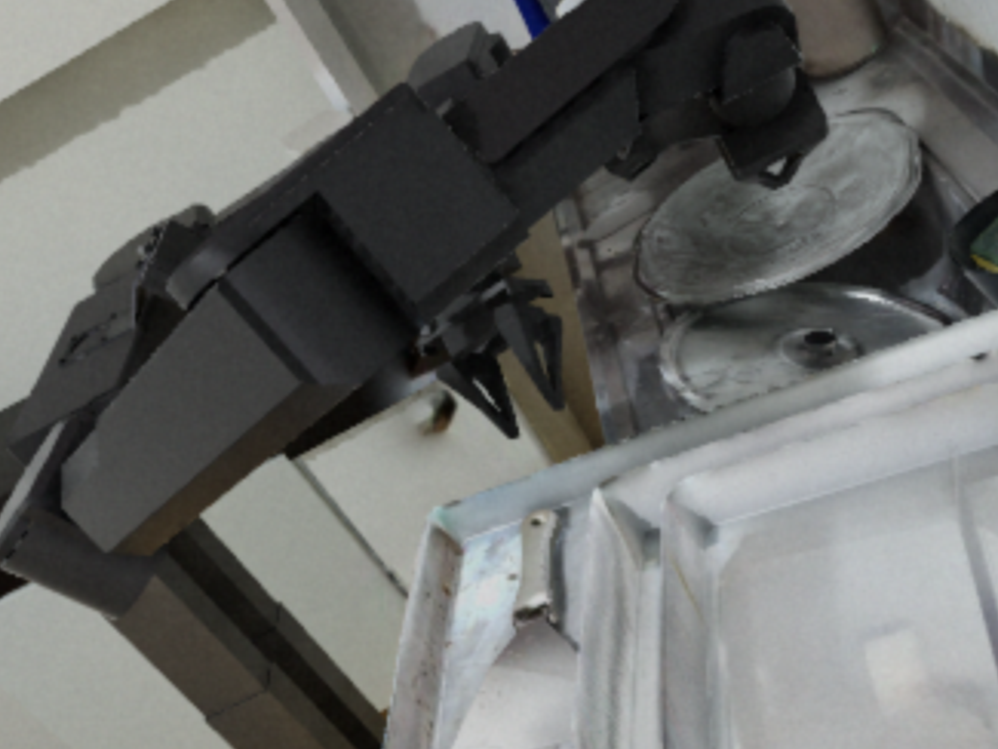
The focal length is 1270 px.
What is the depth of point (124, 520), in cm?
84.3
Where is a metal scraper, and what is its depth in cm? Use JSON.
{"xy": [541, 719], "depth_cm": 85.7}
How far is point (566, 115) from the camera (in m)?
0.695
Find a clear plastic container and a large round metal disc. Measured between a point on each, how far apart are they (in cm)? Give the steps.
Clear plastic container: at (861, 590), depth ≈ 81.9 cm
Large round metal disc: at (686, 237), depth ≈ 141.5 cm
Offset in the image plane ≈ 37.1 cm
Depth offset = 141.5 - 81.9 = 59.6 cm
Straight-line distance = √(offset in the image plane² + depth offset²) = √(37.1² + 59.6²) = 70.2 cm
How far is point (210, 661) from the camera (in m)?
1.229
